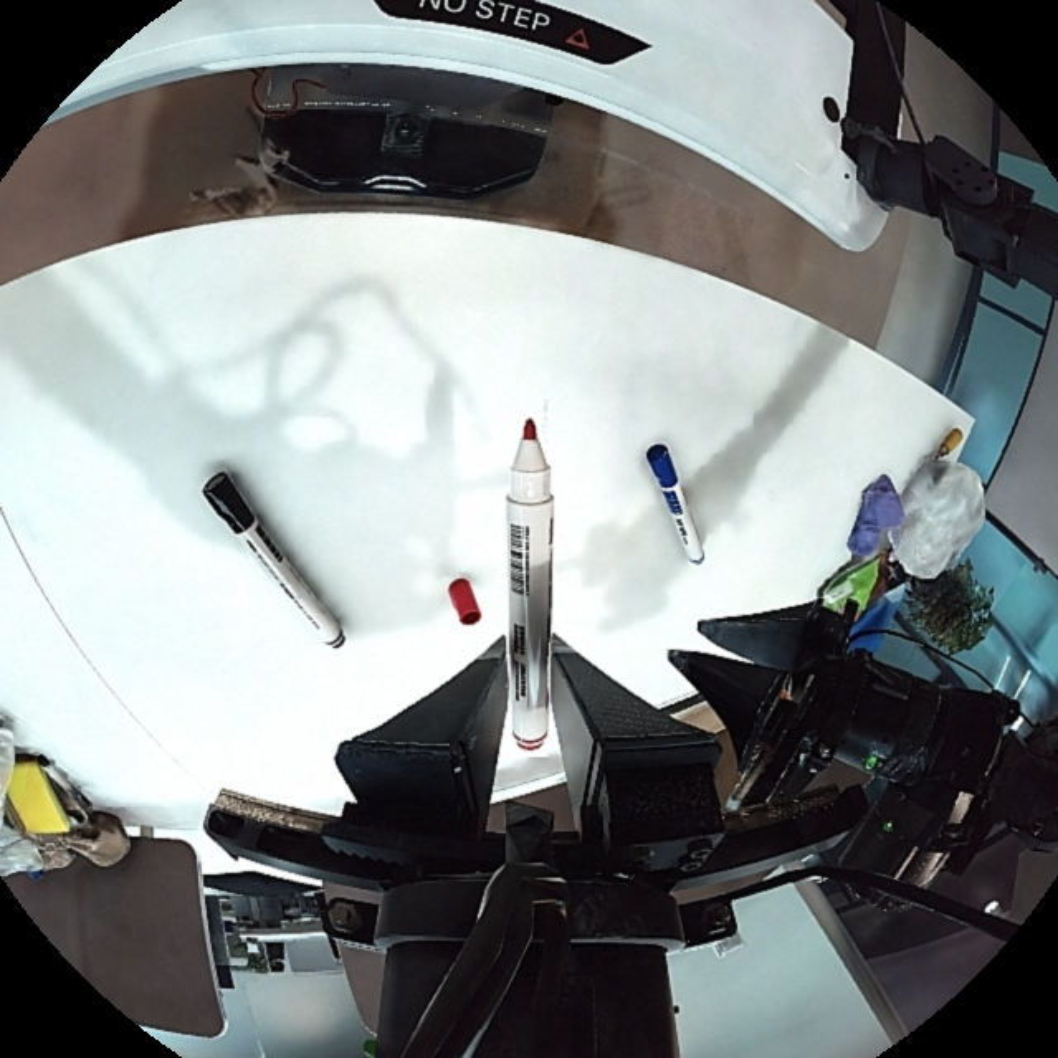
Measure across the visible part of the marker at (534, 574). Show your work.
Real size ≈ 1.4 cm
Edge pixels: (507, 574), (551, 574)
Apparent size = 551 - 507 = 44 px
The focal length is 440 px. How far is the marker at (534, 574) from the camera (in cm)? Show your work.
Distance = focal length * real size / apparent size = 440 * 1.4 / 44 = 14.0 cm
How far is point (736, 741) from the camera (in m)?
0.201
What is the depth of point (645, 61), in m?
0.123
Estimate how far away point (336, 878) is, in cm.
7.2
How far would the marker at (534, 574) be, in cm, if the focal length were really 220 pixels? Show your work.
Distance = focal length * real size / apparent size = 220 * 1.4 / 44 = 7.0 cm
